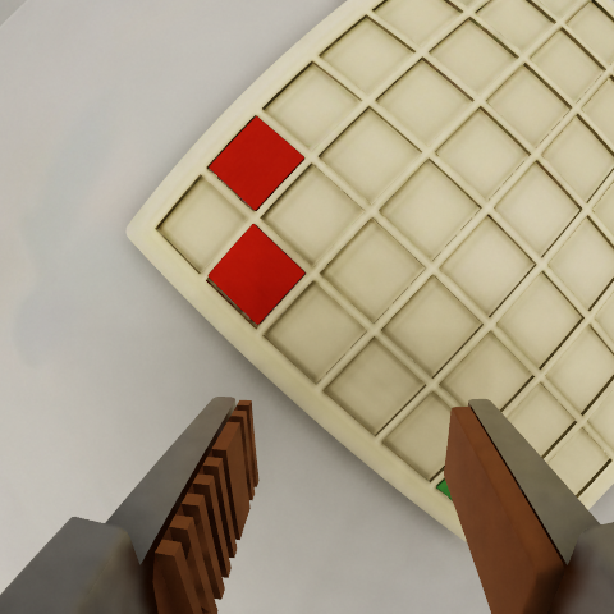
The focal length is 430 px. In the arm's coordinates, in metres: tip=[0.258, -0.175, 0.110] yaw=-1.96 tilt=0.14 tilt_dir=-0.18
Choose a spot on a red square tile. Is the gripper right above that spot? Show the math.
Red square tile: at (253, 181)
Going straight down, the gripper lands at: (356, 357)
Error right in the image ≈ -0.037 m
Error up in the image ≈ 0.061 m
Image right, in the arm's axes = (cos(yaw), sin(yaw)) = (cos(-1.96), sin(-1.96)) = (-0.379, -0.925)
Image up, in the arm's axes = (-sin(yaw), cos(yaw)) = (0.925, -0.379)
Move = error right · image right + error up · image up = -0.037 · (-0.379, -0.925) + 0.061 · (0.925, -0.379) = (0.070, 0.011) m
Target = tip + move = (0.258, -0.175) + (0.070, 0.011) = (0.328, -0.164) m
Distance to move = √(0.070² + 0.011²) = 0.071 m
Lined up (within 0.02 m)? 0.071 ≥ 0.02, so no
